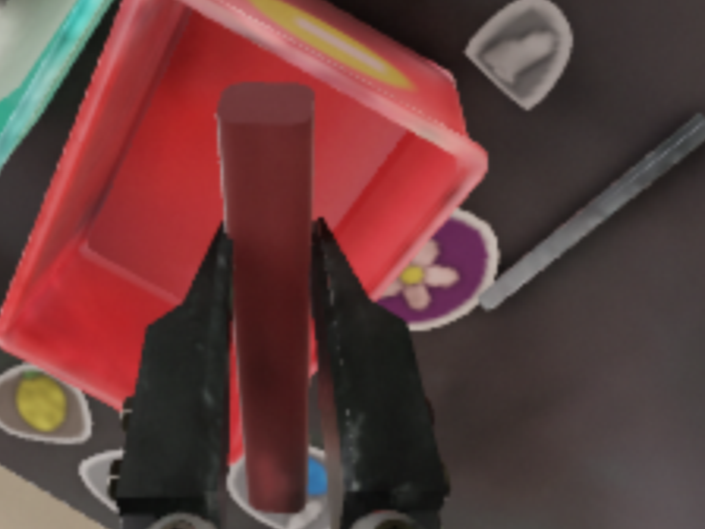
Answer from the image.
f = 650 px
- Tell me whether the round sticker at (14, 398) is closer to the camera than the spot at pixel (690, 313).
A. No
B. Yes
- A. No
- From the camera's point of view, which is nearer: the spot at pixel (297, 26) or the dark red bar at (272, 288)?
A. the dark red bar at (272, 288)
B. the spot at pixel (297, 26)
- A. the dark red bar at (272, 288)
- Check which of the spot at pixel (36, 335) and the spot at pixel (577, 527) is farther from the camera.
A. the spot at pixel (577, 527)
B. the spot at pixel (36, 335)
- A. the spot at pixel (577, 527)
